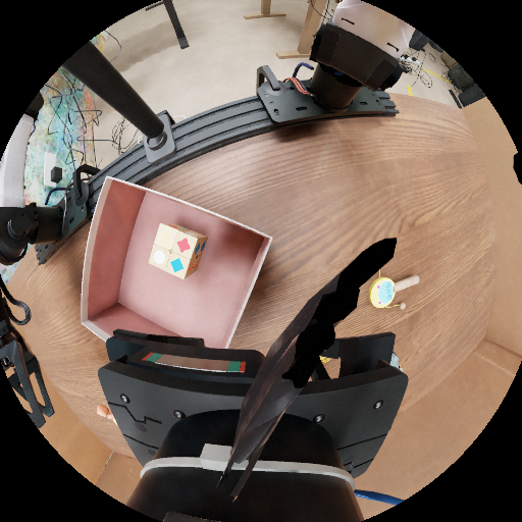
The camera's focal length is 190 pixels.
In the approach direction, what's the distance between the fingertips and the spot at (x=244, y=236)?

10.6 cm

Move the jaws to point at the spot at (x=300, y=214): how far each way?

Right: 5.7 cm and up: 13.2 cm

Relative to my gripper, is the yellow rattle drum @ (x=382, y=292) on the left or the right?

Right

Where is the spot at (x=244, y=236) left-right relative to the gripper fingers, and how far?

Left: 1.7 cm

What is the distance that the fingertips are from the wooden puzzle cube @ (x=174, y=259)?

12.9 cm

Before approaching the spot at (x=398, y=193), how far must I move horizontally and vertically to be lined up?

Right: 22.9 cm and up: 18.1 cm

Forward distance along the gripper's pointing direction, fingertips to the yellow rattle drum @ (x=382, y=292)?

11.7 cm

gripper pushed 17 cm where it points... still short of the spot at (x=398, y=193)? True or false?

False

